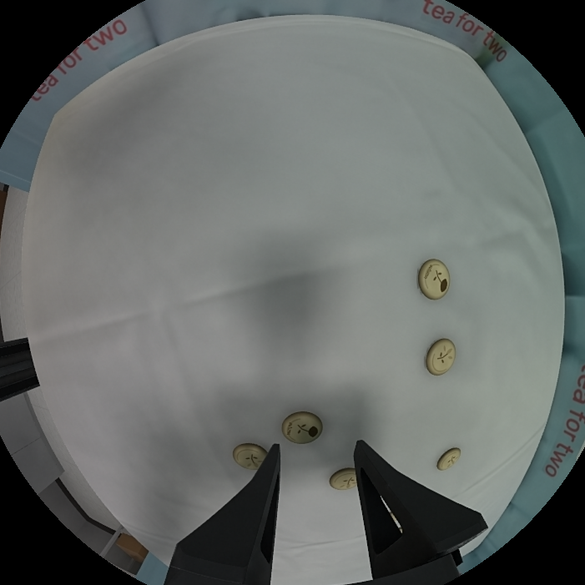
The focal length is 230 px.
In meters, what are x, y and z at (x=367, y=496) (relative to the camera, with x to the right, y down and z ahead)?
(0.034, 0.095, 0.070)

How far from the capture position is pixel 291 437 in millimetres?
118

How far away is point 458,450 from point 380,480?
135 millimetres

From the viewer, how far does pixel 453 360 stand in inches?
4.63

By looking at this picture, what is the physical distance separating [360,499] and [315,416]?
2.22 inches

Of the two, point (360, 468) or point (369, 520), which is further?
point (360, 468)

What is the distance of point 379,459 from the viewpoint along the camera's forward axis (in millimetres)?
73

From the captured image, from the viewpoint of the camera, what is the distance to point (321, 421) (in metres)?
0.120

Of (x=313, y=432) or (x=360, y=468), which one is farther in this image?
(x=313, y=432)

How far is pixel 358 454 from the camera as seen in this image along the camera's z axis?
0.089 meters

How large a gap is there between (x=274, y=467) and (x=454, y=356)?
0.125 metres

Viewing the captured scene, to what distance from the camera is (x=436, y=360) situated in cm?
11.7

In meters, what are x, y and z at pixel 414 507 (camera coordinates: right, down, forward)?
(0.037, 0.065, 0.039)

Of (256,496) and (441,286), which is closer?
(256,496)

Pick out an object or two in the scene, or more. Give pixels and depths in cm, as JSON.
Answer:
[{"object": "beige disc", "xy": [302, 430], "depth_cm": 11.7}]

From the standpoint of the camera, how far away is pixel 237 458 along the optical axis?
118 millimetres

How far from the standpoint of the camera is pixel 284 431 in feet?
0.388

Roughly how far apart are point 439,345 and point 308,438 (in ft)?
0.325
